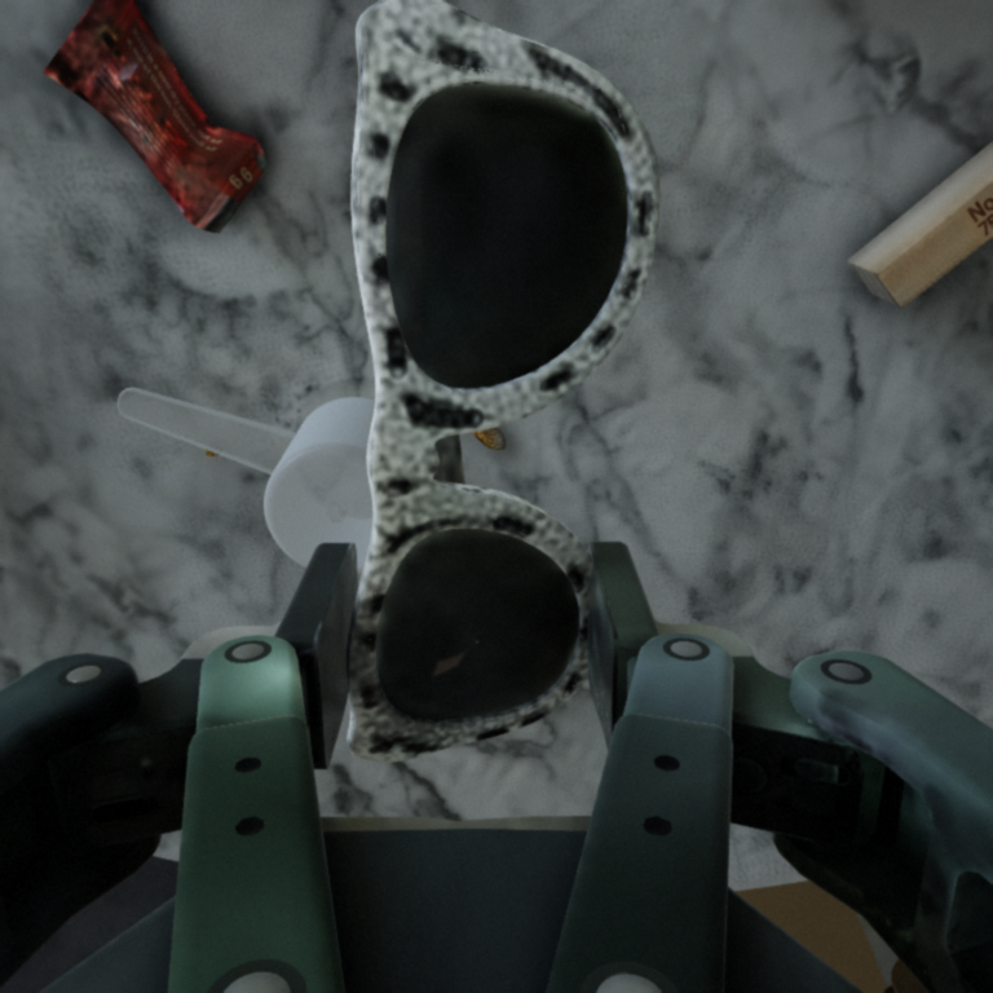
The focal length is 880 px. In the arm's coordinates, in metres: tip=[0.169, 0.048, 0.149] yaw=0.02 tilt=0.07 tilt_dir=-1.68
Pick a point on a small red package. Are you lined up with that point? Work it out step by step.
Small red package: at (186, 159)
Going straight down, the gripper lands at: (490, 371)
Offset right in the image ≈ -0.091 m
Offset up in the image ≈ 0.067 m
Image right, in the arm's axes = (cos(yaw), sin(yaw)) = (cos(0.02), sin(0.02)) = (1.000, 0.020)
Image up, in the arm's axes = (-sin(yaw), cos(yaw)) = (-0.020, 1.000)
Move = offset right * image right + offset up * image up = -0.091 * (1.000, 0.020) + 0.067 * (-0.020, 1.000) = (-0.092, 0.065) m
Target = tip + move = (0.169, 0.048) + (-0.092, 0.065) = (0.077, 0.113) m
Distance to move = sqrt((-0.092)^2 + 0.065^2) = 0.113 m
Lined up (within 0.02 m)? 0.113 >= 0.02, so no
